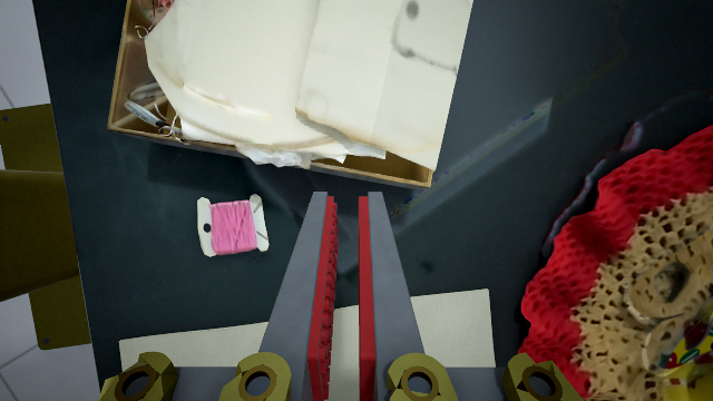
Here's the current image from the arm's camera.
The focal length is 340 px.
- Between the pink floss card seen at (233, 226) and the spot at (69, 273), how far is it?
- 0.371 m.
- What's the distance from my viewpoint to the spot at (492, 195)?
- 0.220 m.
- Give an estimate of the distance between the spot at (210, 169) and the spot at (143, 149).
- 0.044 m.
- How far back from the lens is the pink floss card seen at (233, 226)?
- 0.212 m.
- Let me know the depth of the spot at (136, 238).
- 0.217 m.
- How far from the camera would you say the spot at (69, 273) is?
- 0.432 m.
